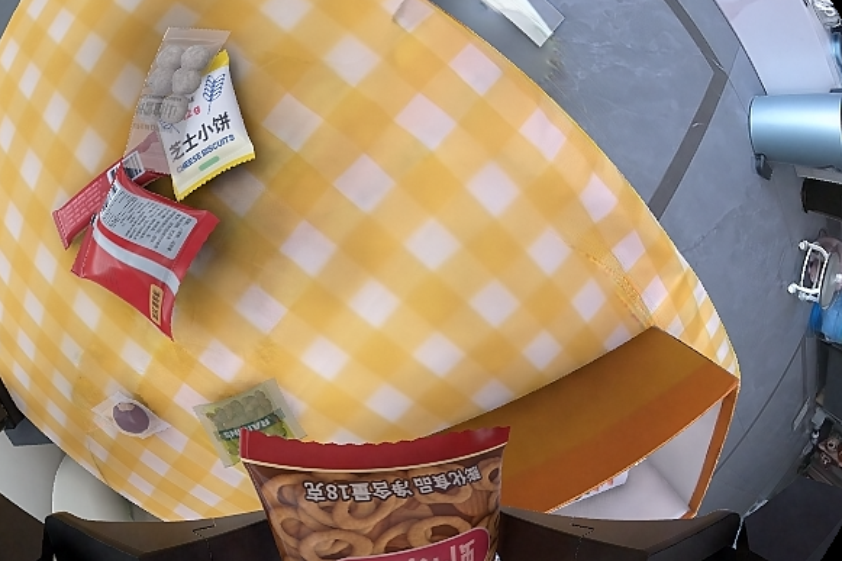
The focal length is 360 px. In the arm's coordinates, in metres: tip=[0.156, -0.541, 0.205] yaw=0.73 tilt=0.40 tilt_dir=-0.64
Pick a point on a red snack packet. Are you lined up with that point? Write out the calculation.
Red snack packet: pixel (87, 203)
Where the gripper would land: (373, 335)
Gap right in the picture ≈ -0.204 m
Gap up in the picture ≈ 0.103 m
Picture right, in the arm's axes = (cos(yaw), sin(yaw)) = (cos(0.73), sin(0.73)) = (0.745, 0.667)
Picture up, in the arm's axes = (-sin(yaw), cos(yaw)) = (-0.667, 0.745)
Move = gap right × picture right + gap up × picture up = -0.204 × (0.745, 0.667) + 0.103 × (-0.667, 0.745) = (-0.221, -0.059) m
New position = tip + move = (0.156, -0.541) + (-0.221, -0.059) = (-0.065, -0.600) m
Distance to move = √((-0.221)² + (-0.059)²) = 0.229 m
Lined up (within 0.02 m)? 0.229 ≥ 0.02, so no
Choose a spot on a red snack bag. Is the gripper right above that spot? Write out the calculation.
Red snack bag: pixel (129, 231)
Where the gripper would land: (373, 335)
Gap right in the picture ≈ -0.149 m
Gap up in the picture ≈ 0.084 m
Picture right, in the arm's axes = (cos(yaw), sin(yaw)) = (cos(0.73), sin(0.73)) = (0.745, 0.667)
Picture up, in the arm's axes = (-sin(yaw), cos(yaw)) = (-0.667, 0.745)
Move = gap right × picture right + gap up × picture up = -0.149 × (0.745, 0.667) + 0.084 × (-0.667, 0.745) = (-0.167, -0.037) m
New position = tip + move = (0.156, -0.541) + (-0.167, -0.037) = (-0.011, -0.578) m
Distance to move = √((-0.167)² + (-0.037)²) = 0.171 m
Lined up (within 0.02 m)? 0.171 ≥ 0.02, so no
